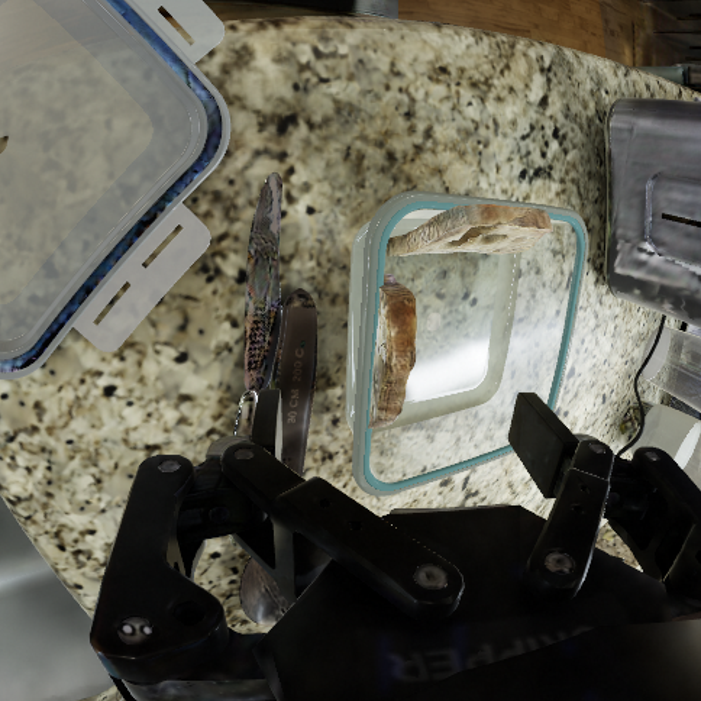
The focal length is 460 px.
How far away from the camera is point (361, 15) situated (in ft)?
3.135

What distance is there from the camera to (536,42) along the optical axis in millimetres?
261

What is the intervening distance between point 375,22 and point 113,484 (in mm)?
302

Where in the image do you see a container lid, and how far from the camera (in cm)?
[3, 252], 16.3 cm

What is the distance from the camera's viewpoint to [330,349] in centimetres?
26.8

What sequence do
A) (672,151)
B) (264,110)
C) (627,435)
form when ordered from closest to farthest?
(264,110), (672,151), (627,435)

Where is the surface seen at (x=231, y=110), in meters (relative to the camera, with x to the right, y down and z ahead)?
(-0.057, -0.117, 0.195)

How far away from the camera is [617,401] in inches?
18.79

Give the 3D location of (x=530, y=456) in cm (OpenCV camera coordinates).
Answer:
(6.2, 3.6, 14.5)

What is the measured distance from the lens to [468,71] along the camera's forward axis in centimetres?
24.4

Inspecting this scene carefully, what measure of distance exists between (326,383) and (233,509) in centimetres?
17.1

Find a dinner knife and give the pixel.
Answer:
(259, 301)

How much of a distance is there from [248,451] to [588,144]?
36.0cm

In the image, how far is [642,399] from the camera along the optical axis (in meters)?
0.507

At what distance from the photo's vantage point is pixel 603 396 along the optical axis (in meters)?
0.452

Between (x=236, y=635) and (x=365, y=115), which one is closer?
(x=236, y=635)

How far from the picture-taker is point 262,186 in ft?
0.710

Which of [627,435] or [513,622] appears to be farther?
[627,435]

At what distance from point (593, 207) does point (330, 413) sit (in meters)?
0.280
